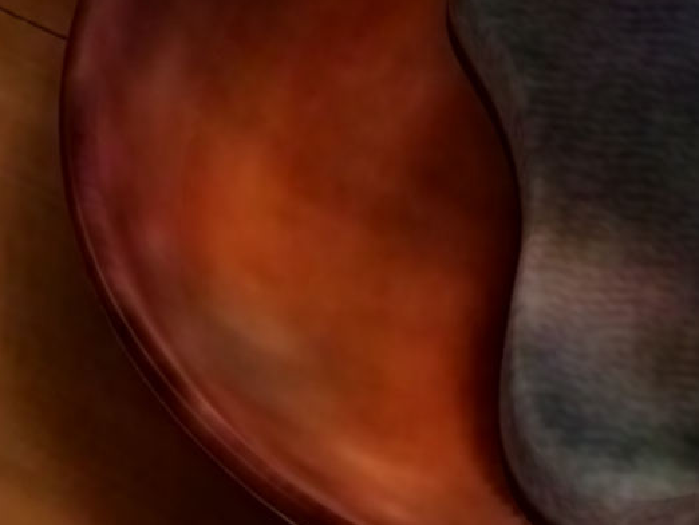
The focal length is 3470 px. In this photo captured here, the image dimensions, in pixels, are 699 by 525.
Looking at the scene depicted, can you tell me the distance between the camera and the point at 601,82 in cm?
57.1

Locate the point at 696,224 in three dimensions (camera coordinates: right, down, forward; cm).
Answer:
(5.5, -0.6, 55.3)

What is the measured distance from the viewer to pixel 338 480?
0.532 metres

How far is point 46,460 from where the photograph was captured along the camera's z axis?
1.850ft

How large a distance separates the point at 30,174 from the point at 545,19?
9.4 cm

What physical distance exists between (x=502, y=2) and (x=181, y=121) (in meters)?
0.058

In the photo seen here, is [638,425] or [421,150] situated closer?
[638,425]

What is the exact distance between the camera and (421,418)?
555 mm

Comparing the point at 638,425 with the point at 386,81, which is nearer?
the point at 638,425

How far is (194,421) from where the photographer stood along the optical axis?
508 millimetres

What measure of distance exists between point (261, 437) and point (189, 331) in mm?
23

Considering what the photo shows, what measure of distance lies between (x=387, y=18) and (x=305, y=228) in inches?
1.86

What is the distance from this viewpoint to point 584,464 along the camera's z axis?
52.5 centimetres

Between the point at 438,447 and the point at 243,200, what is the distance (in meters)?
0.055

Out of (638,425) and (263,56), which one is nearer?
(638,425)

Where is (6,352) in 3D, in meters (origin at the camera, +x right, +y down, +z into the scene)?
(-0.057, 0.015, 0.577)

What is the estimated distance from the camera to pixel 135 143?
558 mm

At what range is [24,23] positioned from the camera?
622 mm

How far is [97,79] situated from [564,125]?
0.251 feet

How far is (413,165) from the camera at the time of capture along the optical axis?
59.0cm

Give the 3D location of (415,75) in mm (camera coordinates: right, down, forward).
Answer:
(11, -32, 600)
